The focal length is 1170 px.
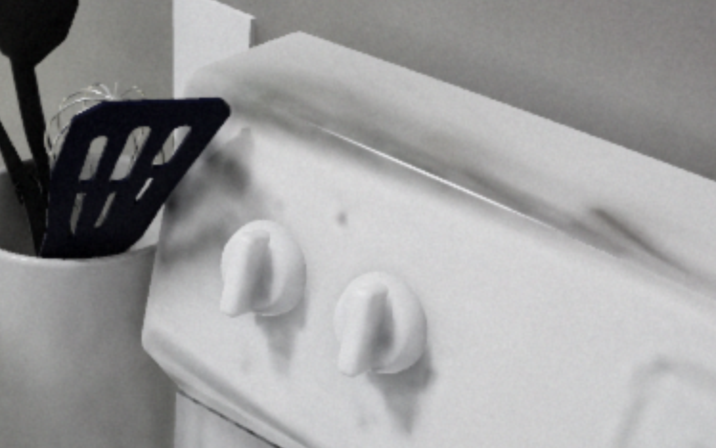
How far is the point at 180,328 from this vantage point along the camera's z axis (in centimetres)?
60.4

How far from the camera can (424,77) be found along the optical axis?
23.21 inches

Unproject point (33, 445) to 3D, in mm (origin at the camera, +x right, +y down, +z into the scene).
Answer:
(-180, 123, 663)

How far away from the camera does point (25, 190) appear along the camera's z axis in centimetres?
68.6

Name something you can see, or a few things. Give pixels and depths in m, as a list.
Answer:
- dark blue slotted spatula [71, 154]: 0.545 m

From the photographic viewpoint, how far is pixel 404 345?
51.1 centimetres

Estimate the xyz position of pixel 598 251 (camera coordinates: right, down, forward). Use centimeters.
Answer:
(9.5, 1.1, 46.2)

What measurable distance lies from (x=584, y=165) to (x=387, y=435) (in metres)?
0.153

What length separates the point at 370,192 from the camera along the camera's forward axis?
0.520m

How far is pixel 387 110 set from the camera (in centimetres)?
55.0

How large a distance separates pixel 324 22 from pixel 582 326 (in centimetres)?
26.5

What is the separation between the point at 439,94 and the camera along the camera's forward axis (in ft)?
1.877

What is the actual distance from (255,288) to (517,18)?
0.186 meters

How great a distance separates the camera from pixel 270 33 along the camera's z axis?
26.91 inches
